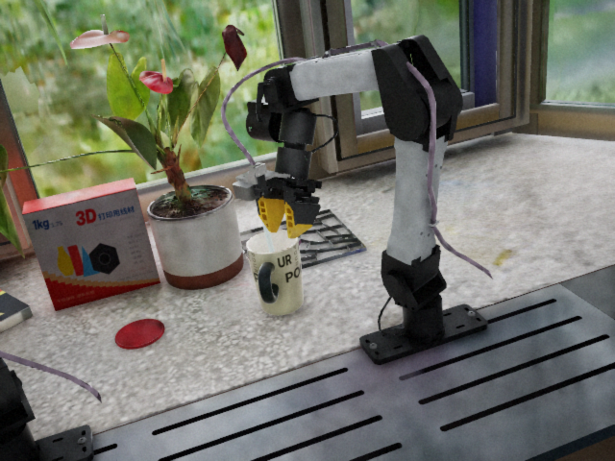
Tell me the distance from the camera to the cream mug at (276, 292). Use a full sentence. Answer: The cream mug at (276, 292) lies at roughly 1.094 m from the camera.
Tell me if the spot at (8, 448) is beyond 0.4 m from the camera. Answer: yes
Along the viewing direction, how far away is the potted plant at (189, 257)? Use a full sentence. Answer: From where the picture was taken, the potted plant at (189, 257) is about 1.226 m away.
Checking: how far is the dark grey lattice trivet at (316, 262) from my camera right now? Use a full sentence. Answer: The z-distance from the camera to the dark grey lattice trivet at (316, 262) is 1.288 m.
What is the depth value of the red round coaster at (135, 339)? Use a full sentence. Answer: The range from the camera to the red round coaster at (135, 339) is 1.121 m.
